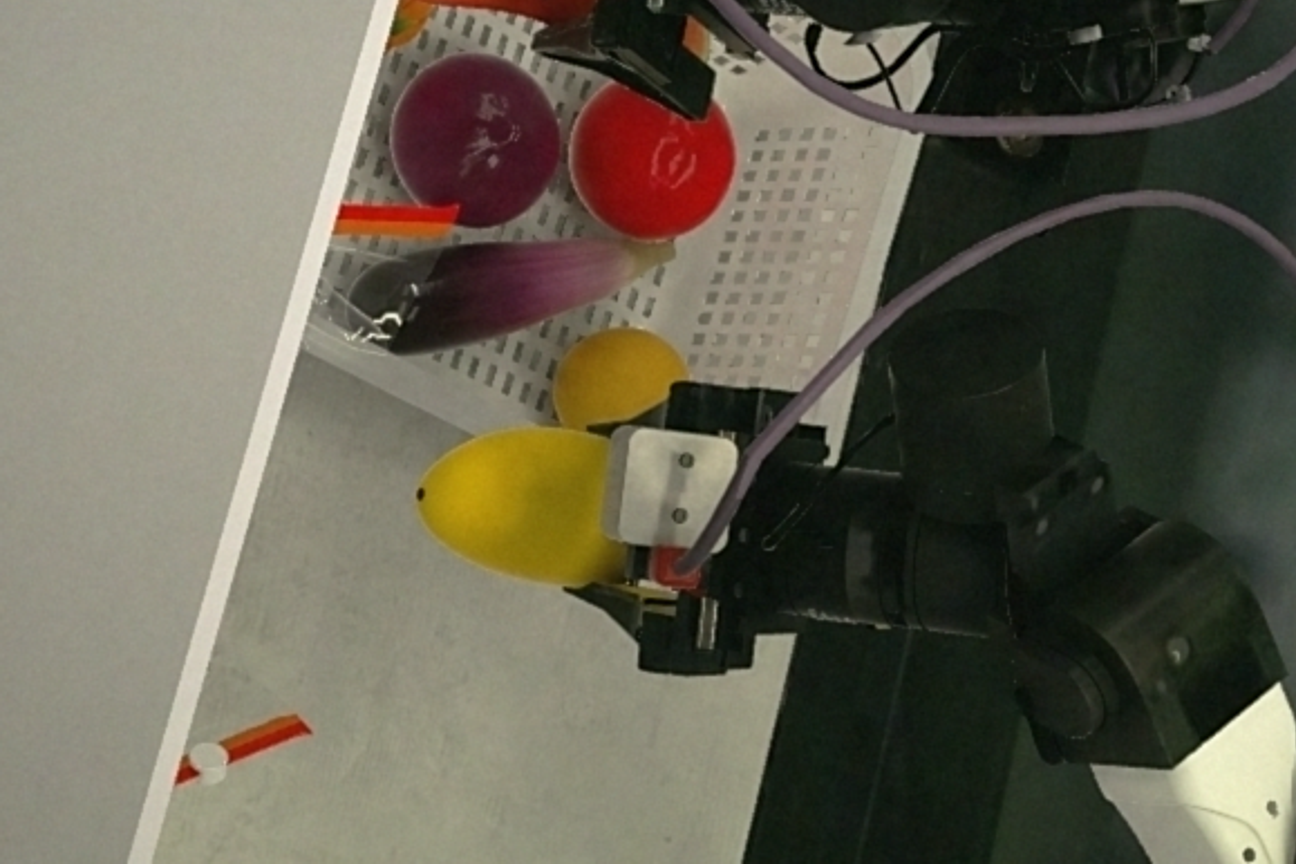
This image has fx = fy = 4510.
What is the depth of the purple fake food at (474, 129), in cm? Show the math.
Physical size ≈ 7.7 cm
Opposite edges: (474, 52), (474, 227)
Size in pixels = 227 - 52 = 175 px
Depth = focal length * physical size / size in pixels = 4510 * 7.7 / 175 = 198.4 cm
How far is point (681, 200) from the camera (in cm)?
201.8
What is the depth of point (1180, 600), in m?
1.609
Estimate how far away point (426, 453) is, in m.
2.008
